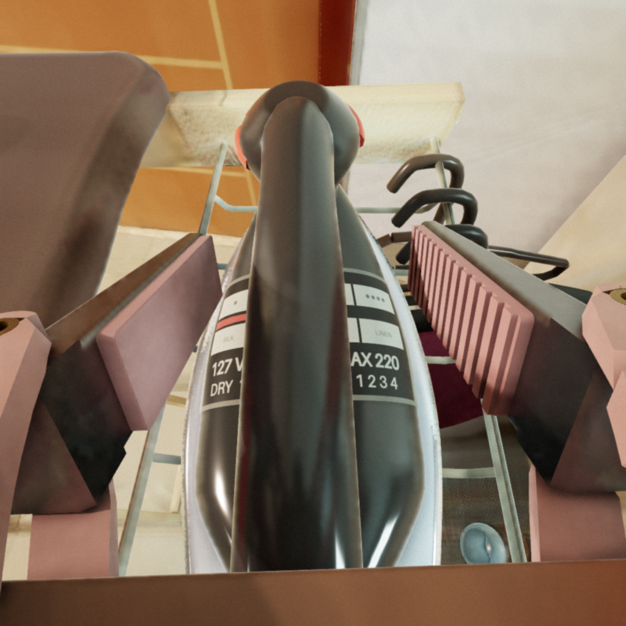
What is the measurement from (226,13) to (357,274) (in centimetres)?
85.3

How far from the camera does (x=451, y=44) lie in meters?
0.666

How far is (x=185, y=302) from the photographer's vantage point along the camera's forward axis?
0.256 feet

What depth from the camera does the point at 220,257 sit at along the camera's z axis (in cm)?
132.5

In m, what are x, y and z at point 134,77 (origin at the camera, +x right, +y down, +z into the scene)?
(-0.116, -0.152, 0.226)

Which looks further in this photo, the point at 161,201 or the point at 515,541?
the point at 161,201

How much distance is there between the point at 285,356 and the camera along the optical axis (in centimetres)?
7.1

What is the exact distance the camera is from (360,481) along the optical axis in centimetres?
10.8

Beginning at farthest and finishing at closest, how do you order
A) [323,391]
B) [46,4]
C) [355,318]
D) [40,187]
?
[46,4] → [40,187] → [355,318] → [323,391]

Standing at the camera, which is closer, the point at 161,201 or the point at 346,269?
the point at 346,269

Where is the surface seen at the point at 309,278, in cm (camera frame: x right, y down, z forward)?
(-0.1, -0.8, 8.1)

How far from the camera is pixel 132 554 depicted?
0.891m

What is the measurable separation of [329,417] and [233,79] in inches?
38.59

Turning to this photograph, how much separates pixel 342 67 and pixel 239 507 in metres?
0.857

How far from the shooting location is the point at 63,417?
1.72 inches

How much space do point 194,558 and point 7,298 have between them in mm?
132

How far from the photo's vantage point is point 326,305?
7.9 cm
